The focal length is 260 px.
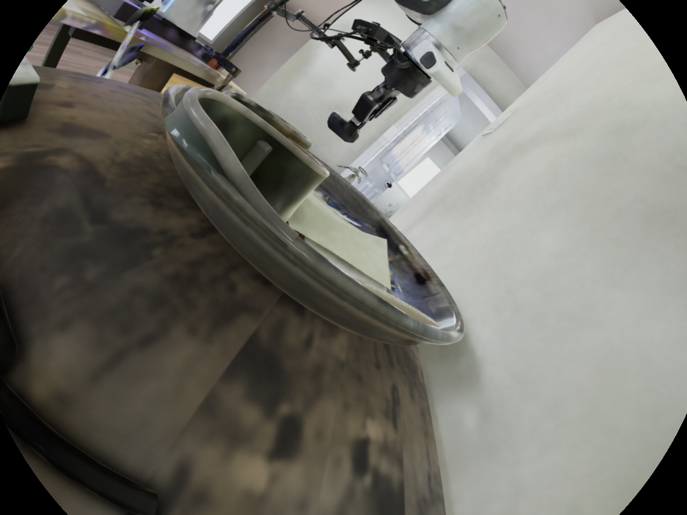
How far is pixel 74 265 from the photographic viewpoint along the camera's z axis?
0.047m

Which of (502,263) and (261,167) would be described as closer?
(261,167)

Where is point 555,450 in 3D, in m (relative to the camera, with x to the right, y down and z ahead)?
(0.106, 0.096, 0.072)

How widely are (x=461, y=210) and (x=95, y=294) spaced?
49.7 cm

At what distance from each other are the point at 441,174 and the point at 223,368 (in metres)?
0.925

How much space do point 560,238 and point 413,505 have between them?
23.4cm

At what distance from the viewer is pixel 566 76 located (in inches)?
17.37

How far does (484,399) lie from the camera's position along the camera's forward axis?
0.138 metres

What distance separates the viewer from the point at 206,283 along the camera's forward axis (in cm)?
9.2

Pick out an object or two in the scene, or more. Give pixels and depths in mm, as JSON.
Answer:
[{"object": "pale yellow paper note", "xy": [338, 231], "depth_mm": 220}, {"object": "large round tray", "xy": [250, 194], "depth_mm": 65}]

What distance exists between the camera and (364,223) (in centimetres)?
31.2

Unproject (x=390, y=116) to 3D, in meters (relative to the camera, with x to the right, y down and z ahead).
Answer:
(0.383, -1.141, 1.862)

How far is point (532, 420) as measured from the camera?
3.84 inches

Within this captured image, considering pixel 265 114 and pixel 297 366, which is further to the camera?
pixel 265 114

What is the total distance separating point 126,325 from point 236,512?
0.189ft

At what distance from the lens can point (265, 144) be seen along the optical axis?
0.408ft

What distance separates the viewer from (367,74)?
1.772 meters

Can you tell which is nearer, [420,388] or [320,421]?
[320,421]
